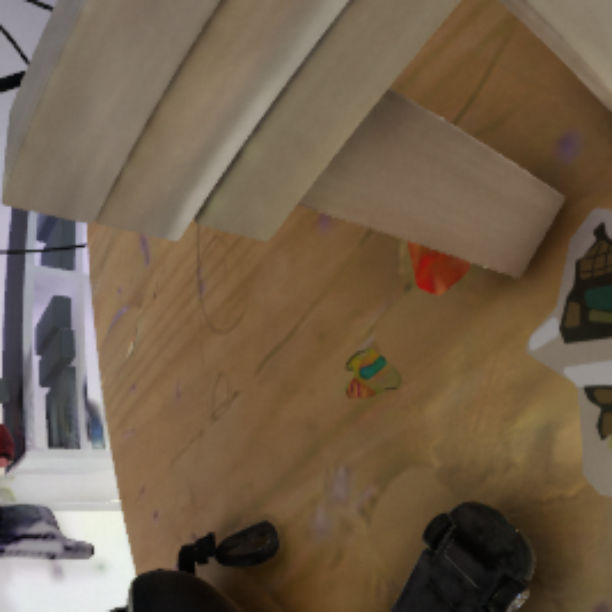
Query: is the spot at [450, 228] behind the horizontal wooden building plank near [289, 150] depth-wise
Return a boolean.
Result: true
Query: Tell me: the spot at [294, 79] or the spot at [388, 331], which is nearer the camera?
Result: the spot at [294, 79]
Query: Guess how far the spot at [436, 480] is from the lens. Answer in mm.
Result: roughly 156 millimetres
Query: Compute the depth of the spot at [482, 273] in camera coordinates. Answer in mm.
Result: roughly 153 millimetres
